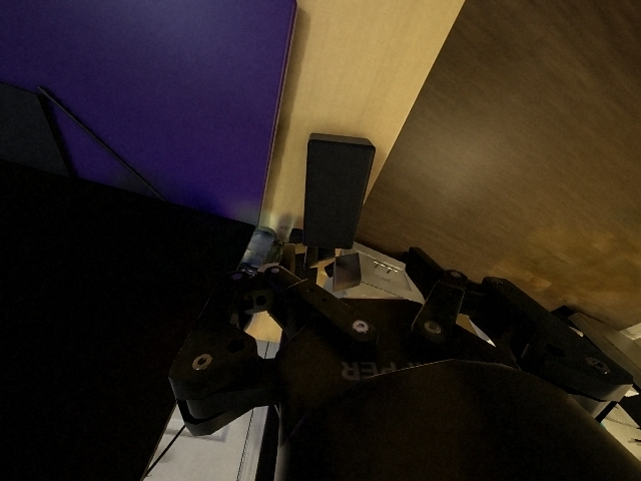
Between pixel (159,47) and pixel (18,271), the one closer to the camera is pixel (18,271).
In this image, the depth of pixel (33,74) is roughly 21.1 cm.
Seen from the camera, of pixel (267,418) and the black rectangular block seen at (343,178) the further one is the black rectangular block seen at (343,178).
The z-distance from the camera to pixel (220,273) is 23.1 cm.
A string stretched from pixel (162,23) to the black rectangular block seen at (343,178) would measure 21.5 cm.
Pixel (303,241) lies at roughly 30.1 cm from the camera.
